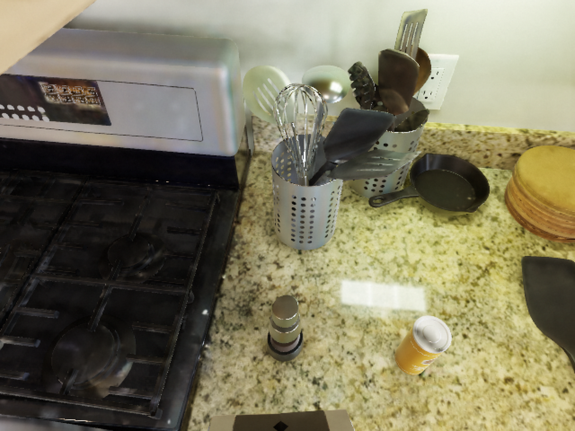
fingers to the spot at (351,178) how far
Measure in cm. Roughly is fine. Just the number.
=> 42
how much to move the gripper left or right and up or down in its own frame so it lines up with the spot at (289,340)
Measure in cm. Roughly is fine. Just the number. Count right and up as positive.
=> [2, -12]
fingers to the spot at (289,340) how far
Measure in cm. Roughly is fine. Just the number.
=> 44
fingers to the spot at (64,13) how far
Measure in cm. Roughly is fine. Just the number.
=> 20
